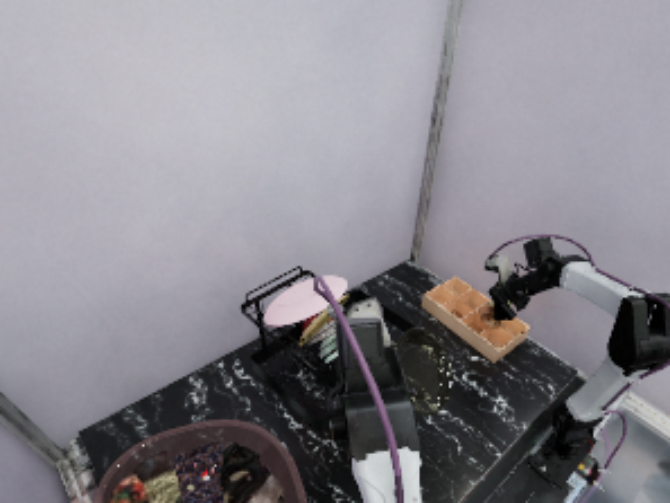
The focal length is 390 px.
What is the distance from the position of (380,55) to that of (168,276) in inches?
28.37

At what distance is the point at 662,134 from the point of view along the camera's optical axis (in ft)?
2.623

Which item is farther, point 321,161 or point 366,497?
point 321,161

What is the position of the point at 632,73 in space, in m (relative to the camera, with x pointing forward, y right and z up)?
(0.822, 0.624, 0.356)

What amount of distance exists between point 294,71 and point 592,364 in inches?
43.82

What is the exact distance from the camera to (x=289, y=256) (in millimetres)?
1140

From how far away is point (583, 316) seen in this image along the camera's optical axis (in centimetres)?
104.2

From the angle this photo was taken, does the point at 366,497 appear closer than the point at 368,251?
Yes

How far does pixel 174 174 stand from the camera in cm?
85.4

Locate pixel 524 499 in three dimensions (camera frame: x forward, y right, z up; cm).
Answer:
(74.0, 42.6, -55.4)

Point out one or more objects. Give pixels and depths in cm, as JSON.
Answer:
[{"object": "light wooden compartment box", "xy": [445, 298], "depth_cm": 127.4}]

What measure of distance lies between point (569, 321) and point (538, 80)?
2.150 feet

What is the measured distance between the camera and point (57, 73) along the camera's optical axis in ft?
2.266

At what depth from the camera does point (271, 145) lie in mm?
960

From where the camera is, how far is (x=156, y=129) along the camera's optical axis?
2.633ft

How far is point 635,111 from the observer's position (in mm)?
832

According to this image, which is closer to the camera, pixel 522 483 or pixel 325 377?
pixel 522 483

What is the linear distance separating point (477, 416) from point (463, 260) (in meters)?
0.586
